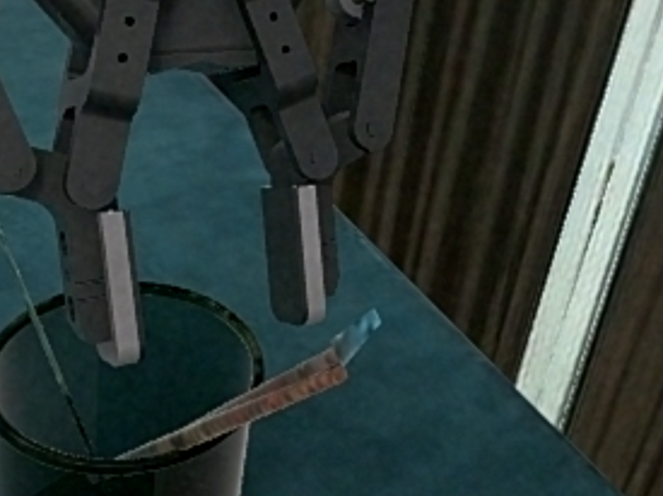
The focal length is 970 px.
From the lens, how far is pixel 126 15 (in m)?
0.234

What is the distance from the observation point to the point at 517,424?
1.548ft

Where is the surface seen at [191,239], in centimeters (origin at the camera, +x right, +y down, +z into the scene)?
(-7.7, -0.6, 56.4)

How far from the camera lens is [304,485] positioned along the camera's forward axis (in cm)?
42.9

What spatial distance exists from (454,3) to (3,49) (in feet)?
1.261

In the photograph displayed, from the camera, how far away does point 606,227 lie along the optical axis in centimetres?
86.9

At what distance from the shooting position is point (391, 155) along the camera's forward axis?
986 millimetres

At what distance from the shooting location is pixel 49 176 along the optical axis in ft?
0.783

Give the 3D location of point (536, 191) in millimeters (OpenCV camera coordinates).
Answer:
(194, -53, 909)

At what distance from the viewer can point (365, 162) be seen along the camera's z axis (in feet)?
3.311

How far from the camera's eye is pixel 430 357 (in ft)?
1.656

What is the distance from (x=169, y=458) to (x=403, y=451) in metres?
0.165
